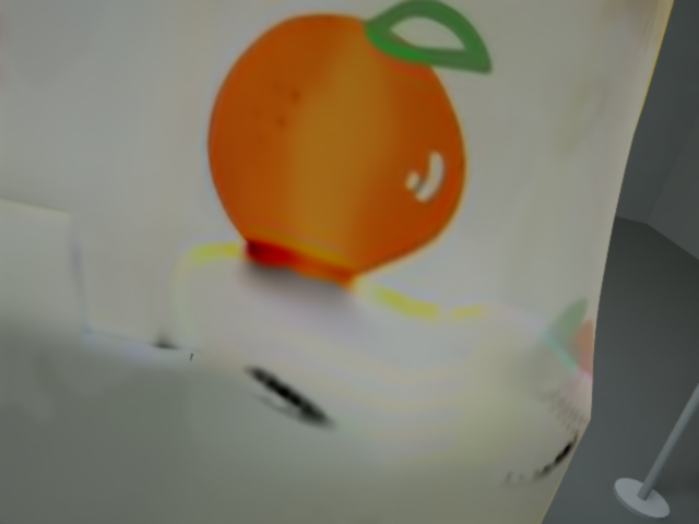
<question>Distance, the spot at [272, 182] to the spot at [209, 156] in m?</question>
<answer>The distance is about 0.042m.</answer>
<question>Distance, the spot at [483, 516] to the spot at [625, 508] in m?</question>
<answer>The distance is about 1.421m.</answer>
<question>Distance, the spot at [237, 290] to the spot at [61, 73] in m?</question>
<answer>The distance is about 0.172m.</answer>
<question>Is the spot at [61, 73] set back farther from the camera than the spot at [483, 516]? Write 1 for yes and 0 for no.</question>
<answer>0</answer>
<question>I'd like the distance from the camera to the spot at [237, 290]. Give it in m.</question>
<answer>It's roughly 0.484m from the lens.</answer>
<question>How far does the spot at [209, 156] lie from the point of view of this shot in m?</question>
<answer>Roughly 0.447m.</answer>
<question>Find the depth of the spot at [272, 182]. Give it in m.</question>
<answer>About 0.458m.</answer>
<question>Say whether the spot at [18, 219] sits closer to the lens than the spot at [625, 508] does. Write 1 for yes and 0 for no.</question>
<answer>1</answer>
